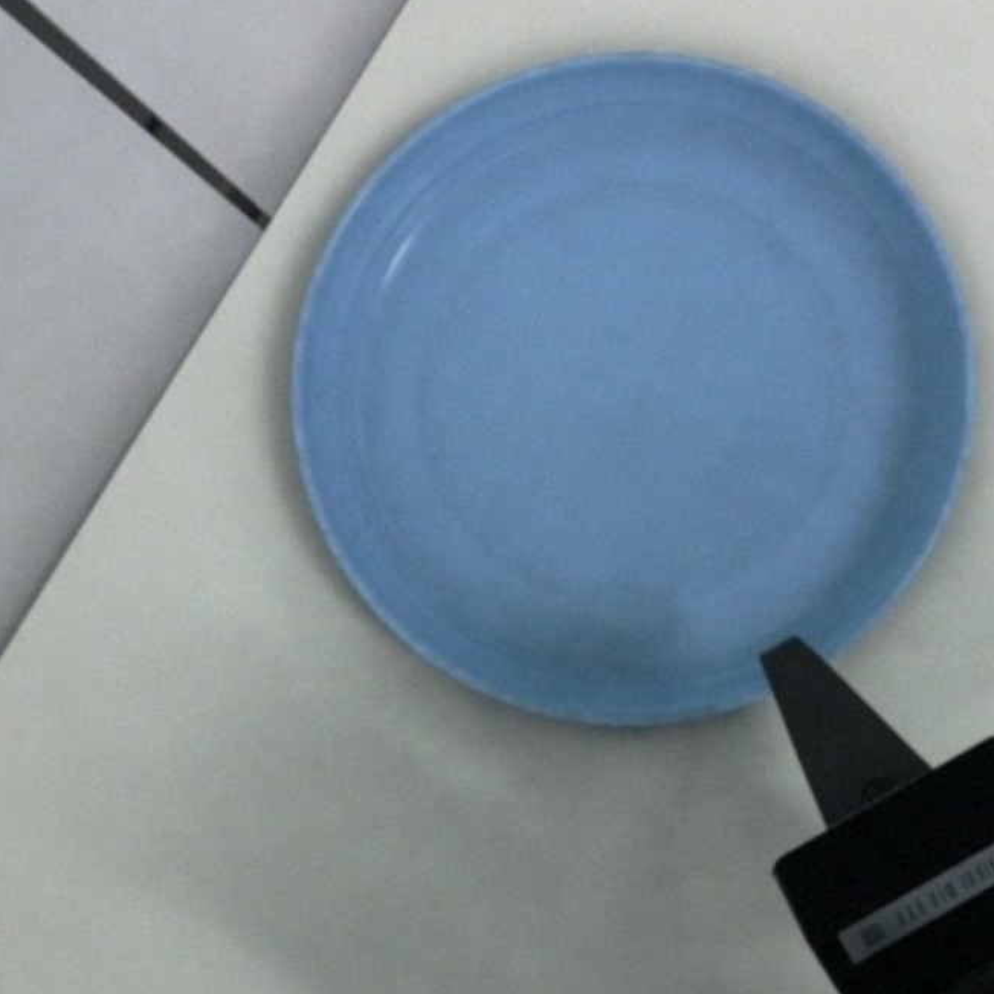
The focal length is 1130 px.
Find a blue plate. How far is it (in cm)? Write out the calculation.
Location: (628, 255)
Edge pixels: (292, 388), (975, 388)
Apparent size = 975 − 292 = 683 px
Real size ≈ 19.9 cm
Distance = focal length × real size / apparent size = 1130 × 19.9 / 683 = 32.9 cm
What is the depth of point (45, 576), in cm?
37.1
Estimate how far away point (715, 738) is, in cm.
33.2
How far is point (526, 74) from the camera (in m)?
0.341
